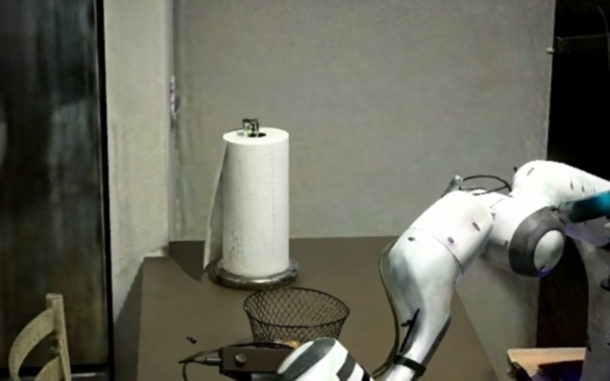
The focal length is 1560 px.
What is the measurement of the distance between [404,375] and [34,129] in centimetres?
118.8

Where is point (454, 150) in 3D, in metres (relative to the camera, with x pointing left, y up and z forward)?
(-0.387, 0.103, 4.057)

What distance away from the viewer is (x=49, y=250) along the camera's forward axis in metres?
3.282

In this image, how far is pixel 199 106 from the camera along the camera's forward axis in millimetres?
3983

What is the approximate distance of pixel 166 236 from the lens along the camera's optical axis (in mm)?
3357

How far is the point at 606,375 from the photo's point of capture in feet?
8.990

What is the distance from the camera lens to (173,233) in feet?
12.547

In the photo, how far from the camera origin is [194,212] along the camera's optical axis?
13.347 ft

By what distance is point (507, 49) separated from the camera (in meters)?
3.983

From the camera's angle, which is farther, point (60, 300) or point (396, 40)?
point (396, 40)

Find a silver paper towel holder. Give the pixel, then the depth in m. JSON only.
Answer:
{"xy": [219, 277], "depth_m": 3.193}

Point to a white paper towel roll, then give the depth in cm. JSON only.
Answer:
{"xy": [263, 232], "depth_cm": 315.3}

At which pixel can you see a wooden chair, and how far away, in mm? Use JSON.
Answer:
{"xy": [55, 311], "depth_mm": 3038}

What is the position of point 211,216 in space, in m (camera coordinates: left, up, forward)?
(0.194, -0.054, 3.230)

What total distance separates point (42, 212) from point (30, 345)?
39.3 centimetres

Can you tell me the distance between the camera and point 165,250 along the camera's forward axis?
3366 mm

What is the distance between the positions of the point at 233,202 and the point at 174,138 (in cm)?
86.2

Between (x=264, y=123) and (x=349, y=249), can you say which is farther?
(x=264, y=123)

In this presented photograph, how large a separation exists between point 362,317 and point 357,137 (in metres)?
1.066

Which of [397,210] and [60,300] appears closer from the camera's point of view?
[60,300]
